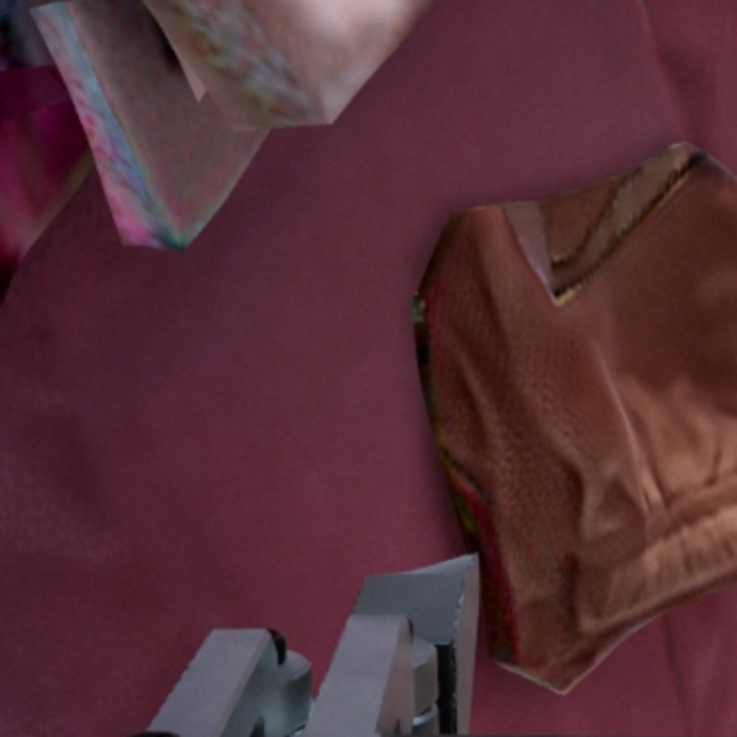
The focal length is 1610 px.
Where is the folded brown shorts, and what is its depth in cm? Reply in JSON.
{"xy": [649, 282], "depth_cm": 46.5}
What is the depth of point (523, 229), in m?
0.399
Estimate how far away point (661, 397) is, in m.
0.472
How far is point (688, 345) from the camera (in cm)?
49.3
